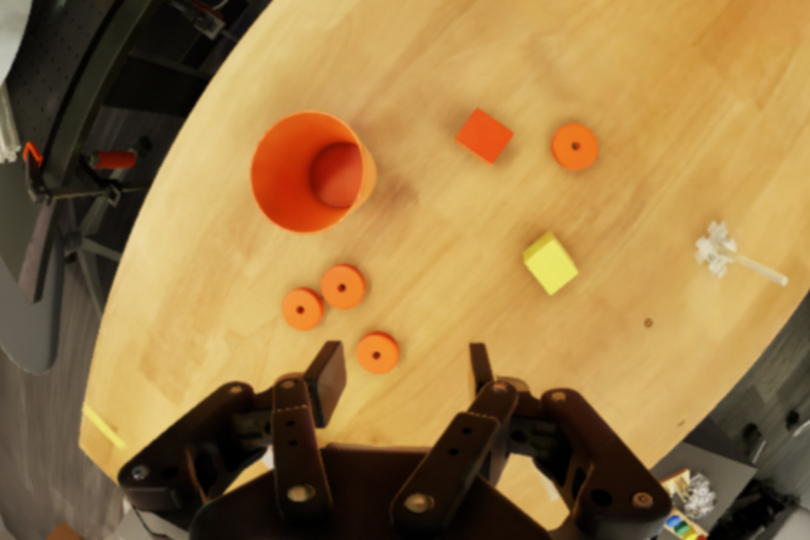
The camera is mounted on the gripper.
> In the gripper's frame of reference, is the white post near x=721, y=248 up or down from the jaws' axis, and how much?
up by 1.3 in
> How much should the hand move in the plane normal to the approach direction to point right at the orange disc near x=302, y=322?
left by 4.2 in, then down by 1.6 in
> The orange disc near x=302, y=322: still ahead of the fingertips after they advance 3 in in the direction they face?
yes
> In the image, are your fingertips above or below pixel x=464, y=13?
below
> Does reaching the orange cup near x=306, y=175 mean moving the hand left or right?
left
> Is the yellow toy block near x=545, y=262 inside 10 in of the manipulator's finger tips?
yes
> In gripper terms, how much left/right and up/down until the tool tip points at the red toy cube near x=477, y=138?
right by 1.5 in, then up by 4.1 in
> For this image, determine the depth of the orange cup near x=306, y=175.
11.2 in
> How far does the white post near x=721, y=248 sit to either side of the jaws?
right by 10.6 in
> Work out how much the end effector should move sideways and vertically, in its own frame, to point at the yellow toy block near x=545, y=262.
right by 3.6 in, then up by 0.6 in
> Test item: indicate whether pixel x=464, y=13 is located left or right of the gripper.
right
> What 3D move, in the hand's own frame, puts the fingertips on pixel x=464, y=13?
right by 1.2 in, then up by 8.5 in, then forward by 6.2 in
